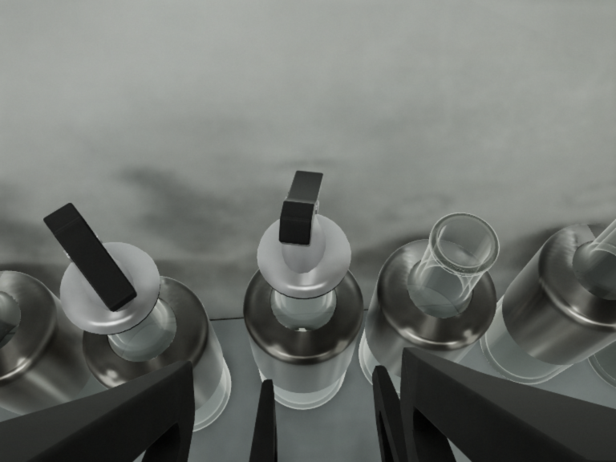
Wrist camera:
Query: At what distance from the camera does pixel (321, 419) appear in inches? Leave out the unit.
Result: 13.0
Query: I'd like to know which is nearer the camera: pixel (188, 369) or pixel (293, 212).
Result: pixel (188, 369)
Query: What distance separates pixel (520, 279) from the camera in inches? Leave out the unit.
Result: 11.3
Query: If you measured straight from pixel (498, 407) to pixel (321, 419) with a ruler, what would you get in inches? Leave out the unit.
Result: 10.9
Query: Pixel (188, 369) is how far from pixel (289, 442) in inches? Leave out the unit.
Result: 8.8
